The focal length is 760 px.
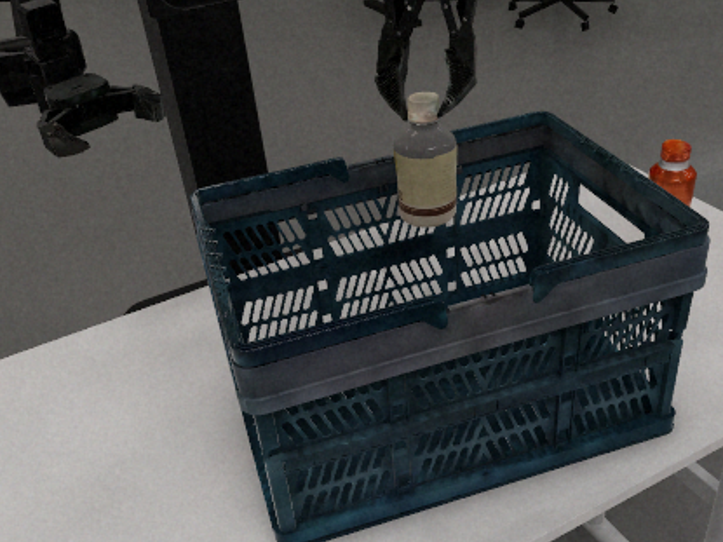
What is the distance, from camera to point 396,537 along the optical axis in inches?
28.80

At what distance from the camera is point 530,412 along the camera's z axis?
2.780 feet

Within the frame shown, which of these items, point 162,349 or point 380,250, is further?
point 162,349

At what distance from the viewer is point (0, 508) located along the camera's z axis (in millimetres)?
804

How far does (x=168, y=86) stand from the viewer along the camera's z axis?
1.44m

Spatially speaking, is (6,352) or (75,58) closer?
(75,58)

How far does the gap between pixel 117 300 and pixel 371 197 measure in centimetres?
175.2

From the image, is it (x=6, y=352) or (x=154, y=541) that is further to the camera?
(x=6, y=352)

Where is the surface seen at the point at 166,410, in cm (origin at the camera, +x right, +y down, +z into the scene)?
(-23.5, 16.8, 90.9)

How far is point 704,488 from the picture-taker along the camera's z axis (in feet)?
4.00

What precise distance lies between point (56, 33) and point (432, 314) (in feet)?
2.28

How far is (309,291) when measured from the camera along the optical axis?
42.88 inches

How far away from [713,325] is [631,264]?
355 millimetres

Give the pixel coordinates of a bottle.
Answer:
(432, 199)

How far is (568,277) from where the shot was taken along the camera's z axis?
0.65 m

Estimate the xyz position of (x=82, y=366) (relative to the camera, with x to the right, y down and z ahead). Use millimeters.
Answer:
(-367, 126, 992)

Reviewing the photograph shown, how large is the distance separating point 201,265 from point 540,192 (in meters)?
1.79

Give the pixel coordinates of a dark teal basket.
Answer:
(384, 391)

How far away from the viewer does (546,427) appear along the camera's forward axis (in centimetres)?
76.5
